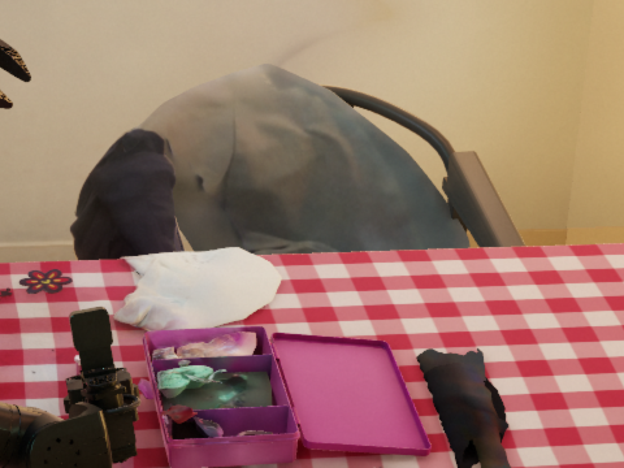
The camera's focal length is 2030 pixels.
The navy garment seen at x=111, y=193 appears at a camera distance of 11.4ft.
From the viewpoint of this photo, the purple sewing box seen at x=364, y=399 is 9.1ft away.
In this photo, of the white cloth seen at x=211, y=294 and the point at x=37, y=429, the one closer to the camera is the point at x=37, y=429.
From the lens, the black fabric seen at x=453, y=378 is about 9.2ft away.
The faceted translucent packet seen at x=215, y=429 appears at a camera distance of 8.6ft.
The estimated distance from the navy garment seen at x=111, y=193 to the faceted translucent packet seen at x=215, y=429 is 3.1ft.
Going straight from the point at x=173, y=378 to the black fabric seen at x=453, y=378 covers 1.3ft.
